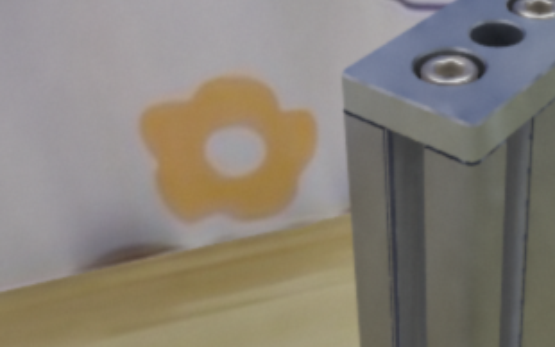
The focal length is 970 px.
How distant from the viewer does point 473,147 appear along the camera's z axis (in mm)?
155

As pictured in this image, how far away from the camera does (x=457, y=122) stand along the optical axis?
154 millimetres

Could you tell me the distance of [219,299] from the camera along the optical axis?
0.579 m

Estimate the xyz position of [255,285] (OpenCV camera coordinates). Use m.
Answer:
(-0.012, 0.065, 0.585)

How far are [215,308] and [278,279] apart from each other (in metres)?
0.040

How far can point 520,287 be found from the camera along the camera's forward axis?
19.0 centimetres

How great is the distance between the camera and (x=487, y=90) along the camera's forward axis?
16.0 cm

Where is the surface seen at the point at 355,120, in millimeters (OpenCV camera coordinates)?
(14, -9, 172)

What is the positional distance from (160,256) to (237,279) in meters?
0.055

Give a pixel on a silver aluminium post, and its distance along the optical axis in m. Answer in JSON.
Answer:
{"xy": [525, 158], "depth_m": 0.171}

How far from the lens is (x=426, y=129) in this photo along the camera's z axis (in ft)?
0.524

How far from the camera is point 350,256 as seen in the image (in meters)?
0.596

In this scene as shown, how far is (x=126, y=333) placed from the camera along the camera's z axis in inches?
22.28
